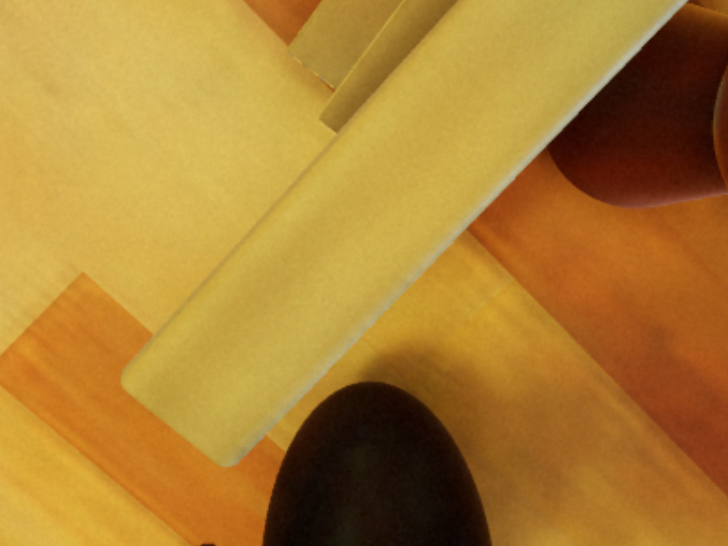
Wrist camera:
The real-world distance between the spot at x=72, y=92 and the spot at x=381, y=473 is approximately 3.4 in.
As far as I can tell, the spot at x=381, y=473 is 3.3 in from the camera.
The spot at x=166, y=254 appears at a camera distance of 4.3 in.
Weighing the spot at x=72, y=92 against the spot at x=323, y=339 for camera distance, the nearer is the spot at x=323, y=339.
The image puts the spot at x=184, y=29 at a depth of 3.7 in.
